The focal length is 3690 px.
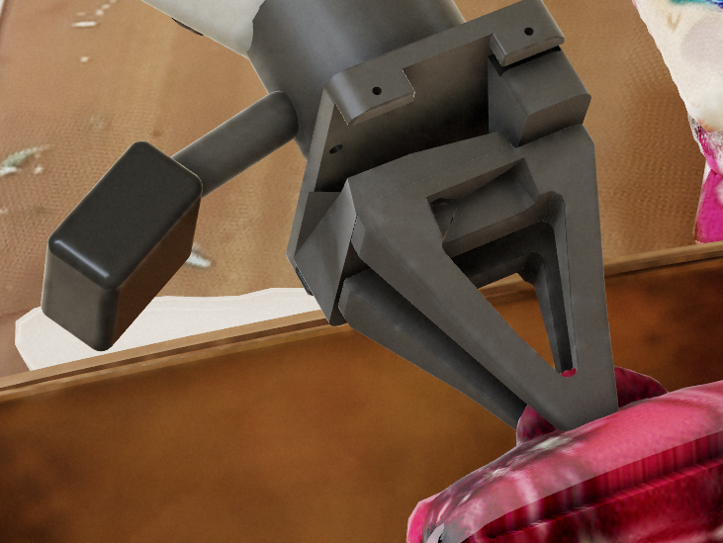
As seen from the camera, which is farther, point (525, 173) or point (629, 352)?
point (629, 352)

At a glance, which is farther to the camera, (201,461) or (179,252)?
(201,461)

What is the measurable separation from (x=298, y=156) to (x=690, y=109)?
0.24m

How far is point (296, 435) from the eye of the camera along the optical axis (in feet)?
3.76

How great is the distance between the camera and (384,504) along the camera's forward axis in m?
1.17

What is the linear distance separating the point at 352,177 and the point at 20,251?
86.1 cm

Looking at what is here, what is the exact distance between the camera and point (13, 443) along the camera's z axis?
44.18 inches

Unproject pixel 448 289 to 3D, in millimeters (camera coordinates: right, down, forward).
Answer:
(23, 5, 954)

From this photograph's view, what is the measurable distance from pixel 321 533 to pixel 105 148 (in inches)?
28.05

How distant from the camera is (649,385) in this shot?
965 millimetres

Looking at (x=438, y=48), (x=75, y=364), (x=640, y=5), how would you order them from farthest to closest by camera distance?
(x=640, y=5) → (x=75, y=364) → (x=438, y=48)

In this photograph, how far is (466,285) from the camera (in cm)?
95.6

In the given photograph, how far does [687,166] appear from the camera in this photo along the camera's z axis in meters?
1.81

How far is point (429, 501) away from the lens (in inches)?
37.60

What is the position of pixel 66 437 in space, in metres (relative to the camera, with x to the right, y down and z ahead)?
(-0.090, 0.051, 1.126)

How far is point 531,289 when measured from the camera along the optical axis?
1.13 metres

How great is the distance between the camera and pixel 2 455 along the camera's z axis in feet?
3.69

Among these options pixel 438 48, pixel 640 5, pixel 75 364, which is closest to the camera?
pixel 438 48

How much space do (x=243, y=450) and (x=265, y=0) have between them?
198 mm

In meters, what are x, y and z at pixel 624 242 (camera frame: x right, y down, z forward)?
(0.126, -0.014, 1.770)

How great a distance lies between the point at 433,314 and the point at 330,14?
0.09 metres

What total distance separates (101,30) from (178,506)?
81.5 cm

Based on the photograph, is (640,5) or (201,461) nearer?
(201,461)
